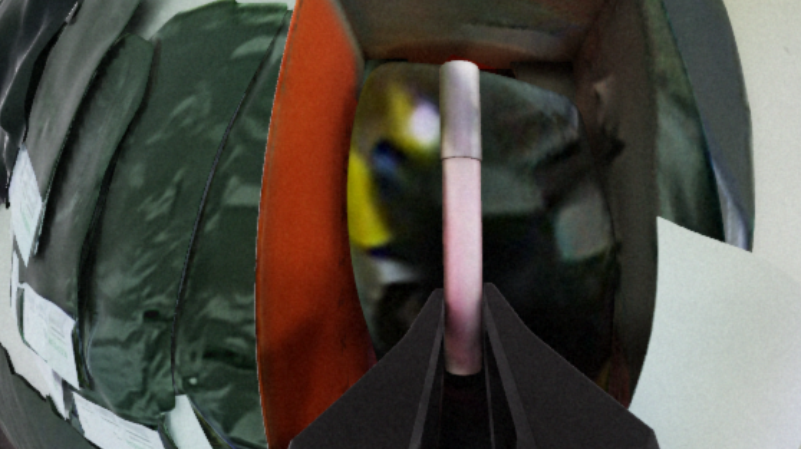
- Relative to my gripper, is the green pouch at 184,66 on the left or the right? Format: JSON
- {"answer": "left"}
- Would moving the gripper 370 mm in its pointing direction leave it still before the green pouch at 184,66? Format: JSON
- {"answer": false}
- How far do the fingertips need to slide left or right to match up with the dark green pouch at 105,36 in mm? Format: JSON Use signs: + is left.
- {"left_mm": 364}
